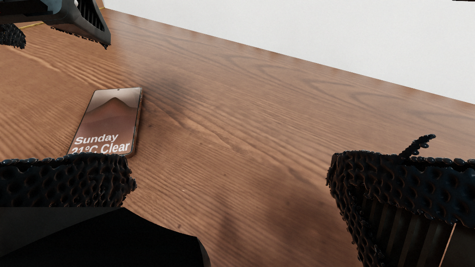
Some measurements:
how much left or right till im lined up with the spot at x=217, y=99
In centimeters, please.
left: 3.3 cm
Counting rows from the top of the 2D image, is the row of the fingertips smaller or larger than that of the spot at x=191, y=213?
smaller
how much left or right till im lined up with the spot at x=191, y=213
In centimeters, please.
left: 4.5 cm
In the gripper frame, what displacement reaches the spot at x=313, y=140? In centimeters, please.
right: 11.9 cm, then down: 5.9 cm, then forward: 21.2 cm
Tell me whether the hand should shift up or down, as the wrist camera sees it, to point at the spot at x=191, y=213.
down
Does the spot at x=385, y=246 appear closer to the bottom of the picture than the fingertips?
yes
